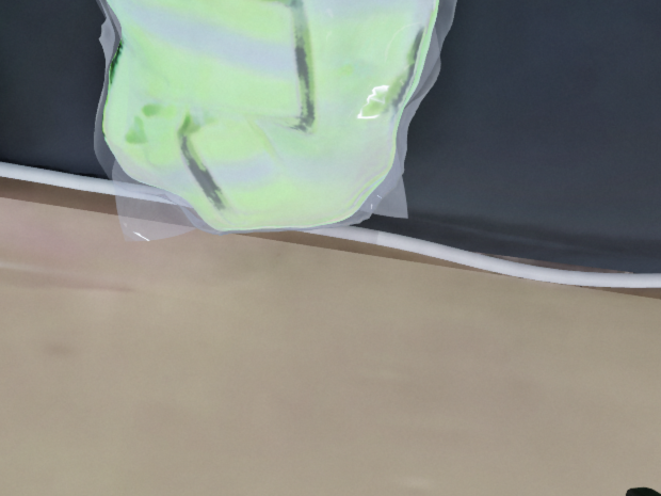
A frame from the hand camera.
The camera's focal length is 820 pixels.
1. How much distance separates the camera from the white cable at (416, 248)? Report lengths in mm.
339 millimeters
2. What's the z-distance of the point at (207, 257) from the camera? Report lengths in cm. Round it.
36 centimeters
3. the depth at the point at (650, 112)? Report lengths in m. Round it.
0.30 meters
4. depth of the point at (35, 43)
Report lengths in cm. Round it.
29 centimeters
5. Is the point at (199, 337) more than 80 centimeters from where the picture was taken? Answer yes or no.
No
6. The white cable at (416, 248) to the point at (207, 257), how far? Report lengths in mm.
92 millimeters
